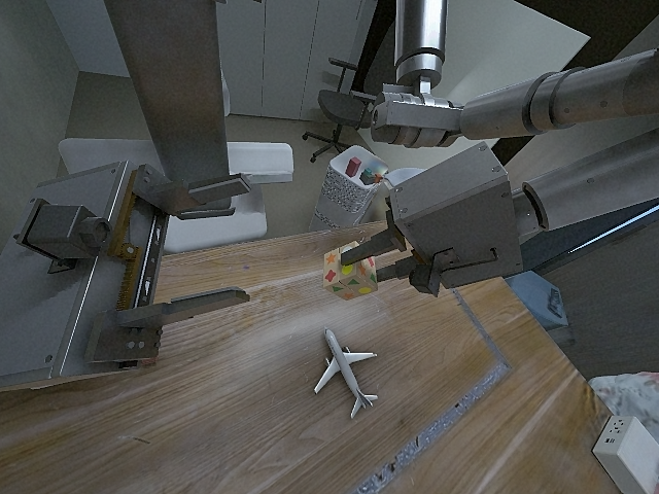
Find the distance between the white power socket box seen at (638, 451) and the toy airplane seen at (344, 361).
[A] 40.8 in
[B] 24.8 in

[B] 24.8 in

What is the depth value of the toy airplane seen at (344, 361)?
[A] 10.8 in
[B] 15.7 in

[B] 15.7 in

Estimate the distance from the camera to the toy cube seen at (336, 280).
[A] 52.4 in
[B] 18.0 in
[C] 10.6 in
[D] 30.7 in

[C] 10.6 in

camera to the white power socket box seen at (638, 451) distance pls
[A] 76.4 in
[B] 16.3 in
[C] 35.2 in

[B] 16.3 in

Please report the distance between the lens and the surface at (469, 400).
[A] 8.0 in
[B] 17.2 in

[B] 17.2 in

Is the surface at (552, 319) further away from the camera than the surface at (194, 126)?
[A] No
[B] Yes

[B] Yes

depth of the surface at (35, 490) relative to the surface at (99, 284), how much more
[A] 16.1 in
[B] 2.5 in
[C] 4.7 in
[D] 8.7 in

[C] 4.7 in

